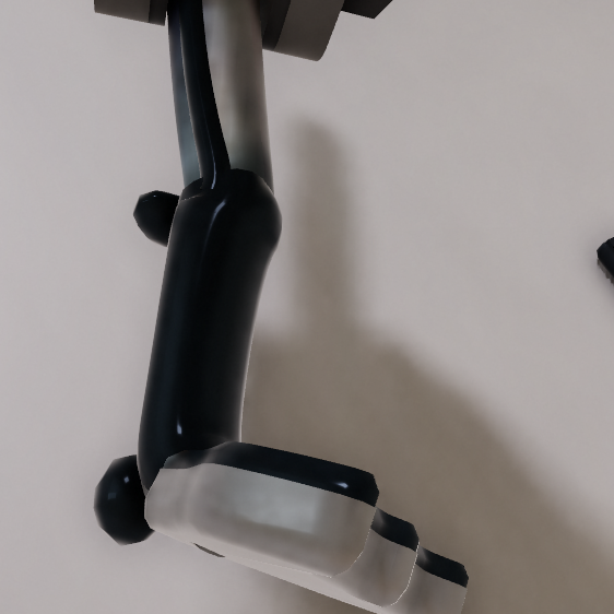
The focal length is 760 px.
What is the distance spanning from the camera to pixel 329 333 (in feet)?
0.359

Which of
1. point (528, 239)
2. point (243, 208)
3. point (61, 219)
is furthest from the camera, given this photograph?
point (528, 239)

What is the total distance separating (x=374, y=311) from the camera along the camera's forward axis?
0.113 m

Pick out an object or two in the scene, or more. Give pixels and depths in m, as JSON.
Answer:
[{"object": "razor handle", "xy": [378, 558], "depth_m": 0.043}]

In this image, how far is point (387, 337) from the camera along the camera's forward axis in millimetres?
111

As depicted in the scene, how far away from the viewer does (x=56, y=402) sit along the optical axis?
94mm

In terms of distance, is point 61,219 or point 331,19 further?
point 61,219

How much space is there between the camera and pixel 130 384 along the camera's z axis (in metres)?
0.098

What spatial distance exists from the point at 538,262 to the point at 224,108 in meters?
0.078

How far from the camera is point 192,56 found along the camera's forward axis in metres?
0.069

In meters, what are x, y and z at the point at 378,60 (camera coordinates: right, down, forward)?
(0.014, -0.047, 0.146)

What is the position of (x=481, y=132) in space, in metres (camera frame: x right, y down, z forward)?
(0.033, -0.033, 0.143)

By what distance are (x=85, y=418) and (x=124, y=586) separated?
0.021 metres

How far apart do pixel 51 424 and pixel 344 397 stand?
37mm

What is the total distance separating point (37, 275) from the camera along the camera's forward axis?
0.103 meters

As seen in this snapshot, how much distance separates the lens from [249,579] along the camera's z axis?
0.088 metres

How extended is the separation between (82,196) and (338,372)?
44 mm

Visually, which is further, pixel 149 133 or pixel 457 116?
pixel 457 116
